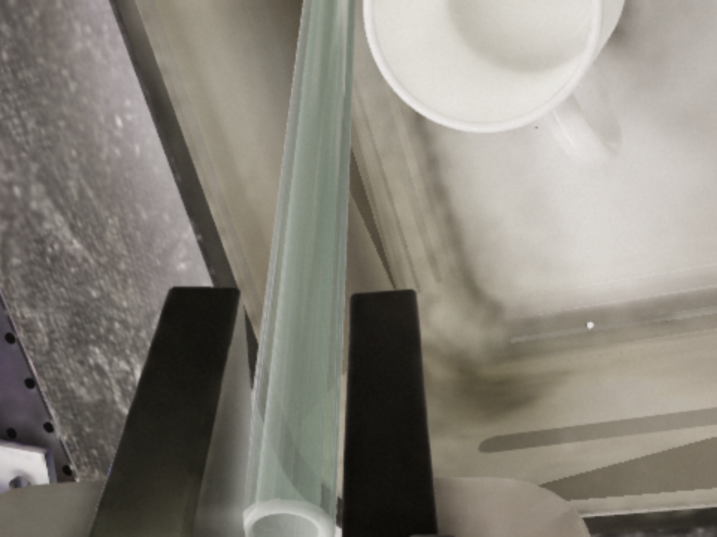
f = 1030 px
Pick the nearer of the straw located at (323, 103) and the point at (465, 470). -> the straw located at (323, 103)
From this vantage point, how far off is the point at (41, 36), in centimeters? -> approx. 31.8 centimetres
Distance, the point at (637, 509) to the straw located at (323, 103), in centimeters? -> approx. 21.1 centimetres
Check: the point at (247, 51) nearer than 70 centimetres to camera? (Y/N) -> Y
